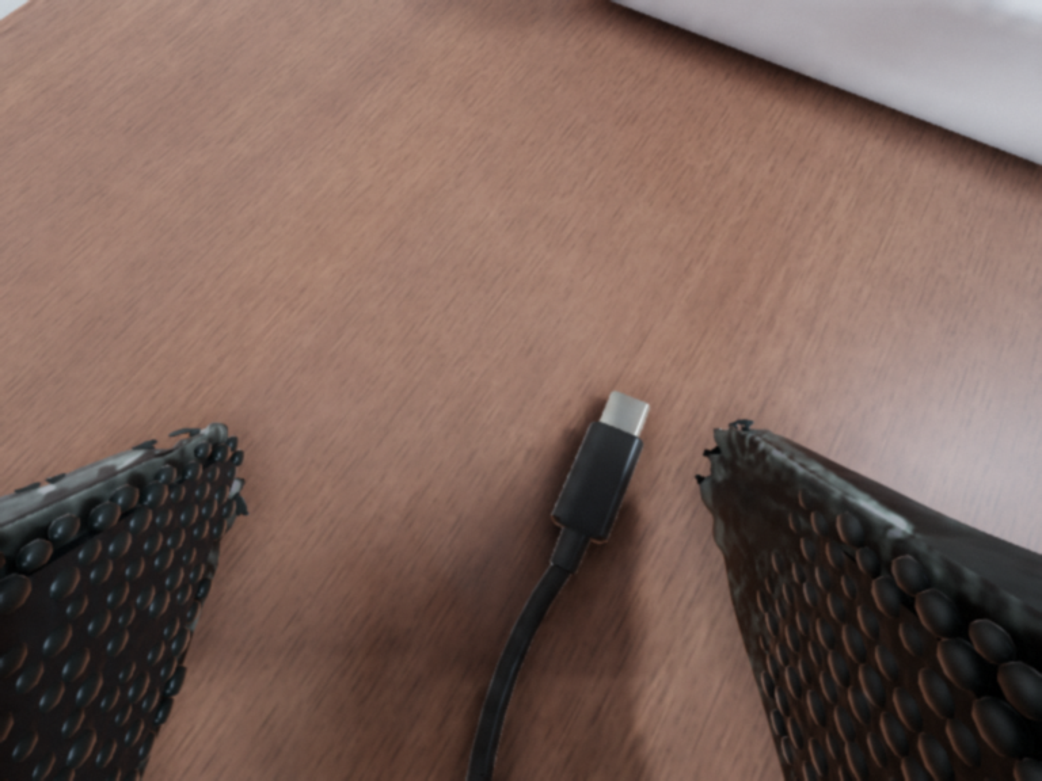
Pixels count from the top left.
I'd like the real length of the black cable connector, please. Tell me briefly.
Looks like 3.6 cm.
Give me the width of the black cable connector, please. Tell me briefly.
roughly 1.1 cm
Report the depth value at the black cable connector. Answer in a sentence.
The depth is 10.0 cm.
